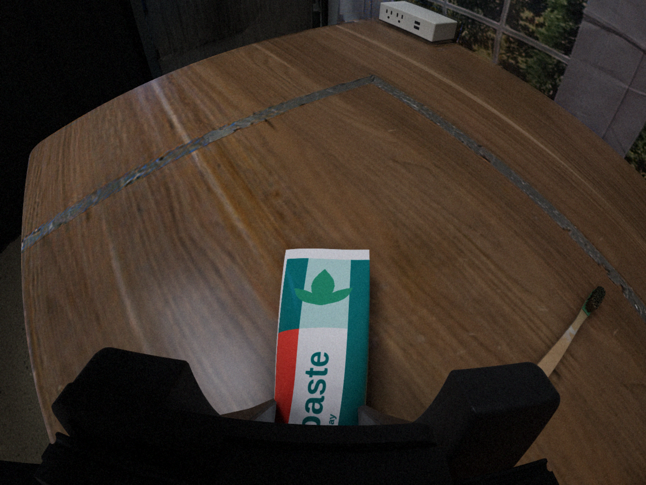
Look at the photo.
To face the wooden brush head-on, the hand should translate 217 mm to the right and 18 mm up.
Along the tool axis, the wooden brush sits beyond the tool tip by 54 mm.
